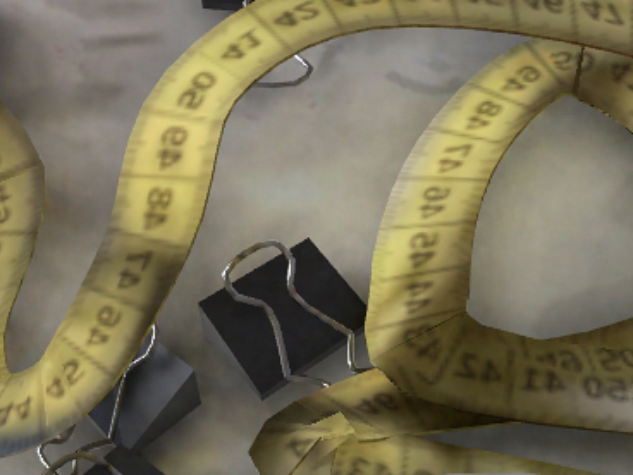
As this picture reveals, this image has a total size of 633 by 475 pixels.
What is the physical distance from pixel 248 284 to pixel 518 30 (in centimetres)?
6.1

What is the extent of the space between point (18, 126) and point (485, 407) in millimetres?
92

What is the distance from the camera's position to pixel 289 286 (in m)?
0.343

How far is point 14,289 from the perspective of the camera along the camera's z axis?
334 millimetres

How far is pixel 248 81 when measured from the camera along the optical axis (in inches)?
12.53

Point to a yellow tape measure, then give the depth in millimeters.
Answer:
[470,379], 323 millimeters

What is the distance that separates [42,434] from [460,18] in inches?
3.58

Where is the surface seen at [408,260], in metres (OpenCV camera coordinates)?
(0.015, 0.004, 0.340)

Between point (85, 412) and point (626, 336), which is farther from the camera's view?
point (626, 336)

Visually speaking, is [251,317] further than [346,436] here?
Yes

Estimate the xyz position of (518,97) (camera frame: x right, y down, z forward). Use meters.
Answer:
(0.034, -0.024, 0.356)

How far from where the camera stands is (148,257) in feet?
1.037

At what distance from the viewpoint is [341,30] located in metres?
0.321

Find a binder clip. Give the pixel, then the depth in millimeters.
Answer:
(307, 291), 345 millimeters

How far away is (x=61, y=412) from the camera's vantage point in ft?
1.021

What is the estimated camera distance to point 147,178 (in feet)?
1.054

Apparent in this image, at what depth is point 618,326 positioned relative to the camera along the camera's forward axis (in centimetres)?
33.8

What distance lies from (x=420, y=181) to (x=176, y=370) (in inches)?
2.10
